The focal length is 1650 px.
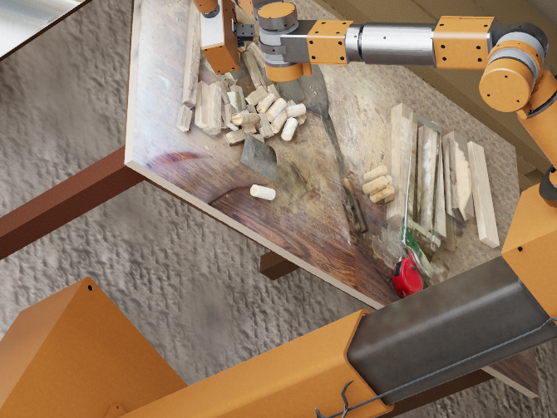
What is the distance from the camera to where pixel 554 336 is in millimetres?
2609

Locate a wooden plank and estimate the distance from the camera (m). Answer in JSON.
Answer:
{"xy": [424, 147], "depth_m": 3.526}

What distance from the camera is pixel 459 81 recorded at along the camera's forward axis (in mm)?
4676

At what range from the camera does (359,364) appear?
277.2 cm

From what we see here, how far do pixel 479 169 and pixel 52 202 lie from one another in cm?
107.7

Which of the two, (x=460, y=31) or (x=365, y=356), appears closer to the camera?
(x=460, y=31)

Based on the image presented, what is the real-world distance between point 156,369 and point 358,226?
0.52 m

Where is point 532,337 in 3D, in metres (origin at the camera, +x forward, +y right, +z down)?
(2.623, 0.402, 0.204)

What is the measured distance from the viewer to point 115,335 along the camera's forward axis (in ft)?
10.91

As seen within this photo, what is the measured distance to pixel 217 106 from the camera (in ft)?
9.89

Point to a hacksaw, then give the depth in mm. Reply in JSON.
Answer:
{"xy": [411, 247], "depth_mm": 3282}

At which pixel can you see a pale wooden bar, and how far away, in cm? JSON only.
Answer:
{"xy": [480, 195], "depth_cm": 362.6}

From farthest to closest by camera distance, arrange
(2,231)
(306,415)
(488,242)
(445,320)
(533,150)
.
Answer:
(533,150) > (488,242) > (2,231) > (306,415) > (445,320)

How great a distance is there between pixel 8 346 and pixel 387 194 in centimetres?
81.4

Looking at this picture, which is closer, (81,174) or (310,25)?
(310,25)

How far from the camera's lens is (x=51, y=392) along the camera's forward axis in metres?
3.13

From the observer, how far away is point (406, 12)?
4.60 m

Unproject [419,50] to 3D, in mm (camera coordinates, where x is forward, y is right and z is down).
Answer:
(2485, 212, -238)

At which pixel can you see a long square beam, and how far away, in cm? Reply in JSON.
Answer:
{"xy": [399, 115], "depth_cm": 346.8}

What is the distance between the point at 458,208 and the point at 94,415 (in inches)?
35.31

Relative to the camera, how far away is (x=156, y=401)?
10.329ft
